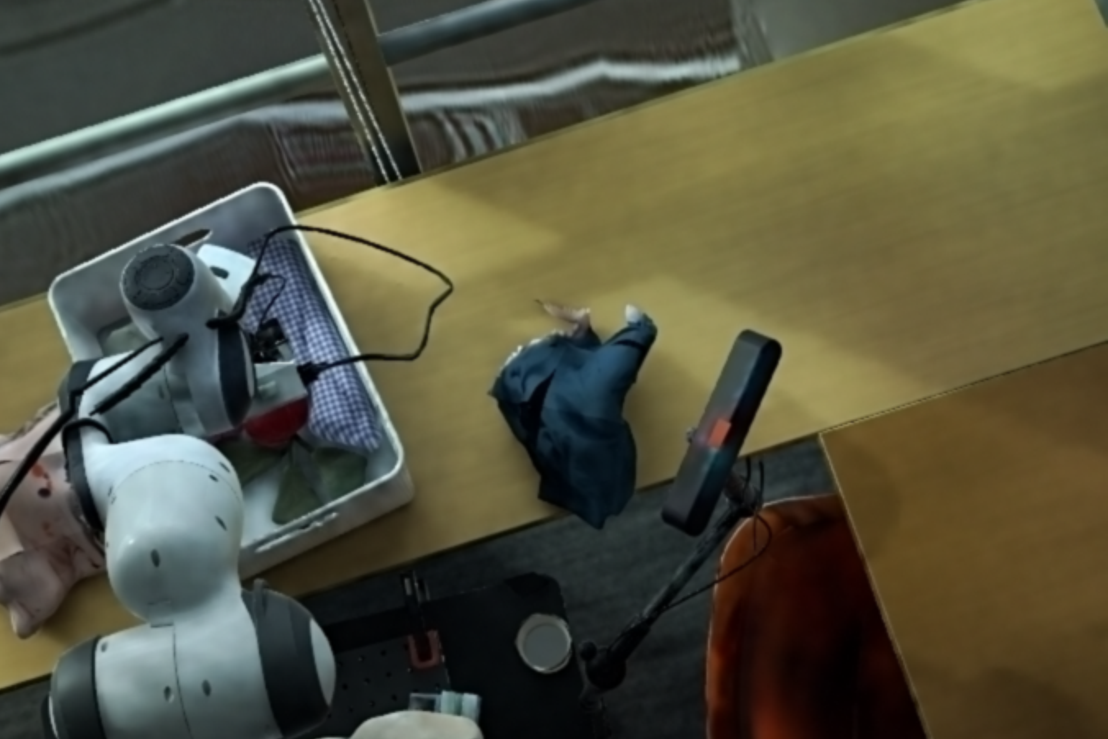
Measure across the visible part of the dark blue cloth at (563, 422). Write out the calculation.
Real size ≈ 22.3 cm
Edge pixels: (552, 504), (579, 311)
Apparent size = √((579 - 552)² + (504 - 311)²) = 195 px
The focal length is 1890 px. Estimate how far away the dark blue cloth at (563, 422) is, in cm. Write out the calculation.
Distance = focal length · real size / apparent size = 1890 · 22.3 / 195 = 216.1 cm
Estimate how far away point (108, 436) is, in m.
1.681
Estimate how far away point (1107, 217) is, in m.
2.210
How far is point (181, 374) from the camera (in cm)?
173.9
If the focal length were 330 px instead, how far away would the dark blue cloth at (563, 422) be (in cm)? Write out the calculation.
Distance = focal length · real size / apparent size = 330 · 22.3 / 195 = 37.7 cm
